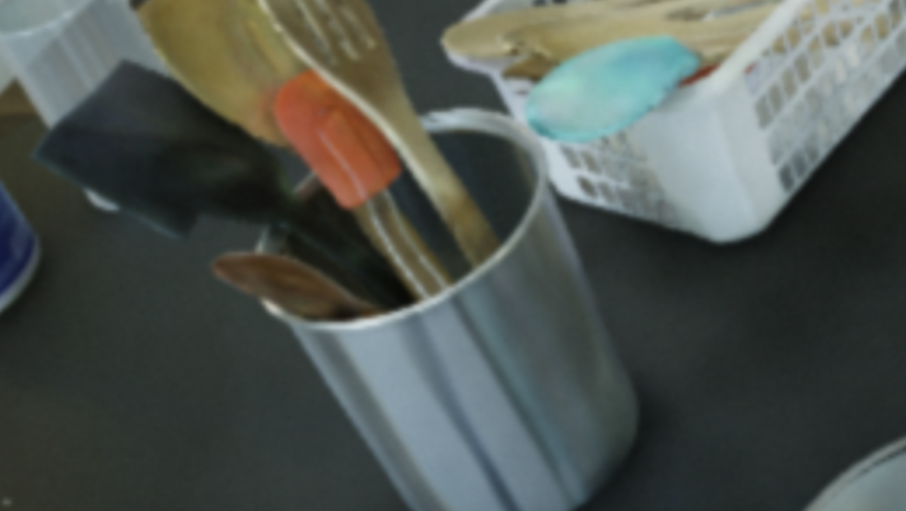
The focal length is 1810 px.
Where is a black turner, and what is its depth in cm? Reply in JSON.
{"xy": [124, 127], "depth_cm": 86.1}
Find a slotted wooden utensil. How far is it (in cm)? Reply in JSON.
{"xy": [337, 36], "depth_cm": 87.7}
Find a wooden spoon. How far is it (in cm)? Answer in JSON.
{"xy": [250, 267], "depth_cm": 78.6}
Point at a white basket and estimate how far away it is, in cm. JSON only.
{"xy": [743, 173], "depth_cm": 97.5}
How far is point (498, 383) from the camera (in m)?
0.825
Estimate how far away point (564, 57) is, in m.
0.939
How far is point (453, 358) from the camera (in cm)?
80.9
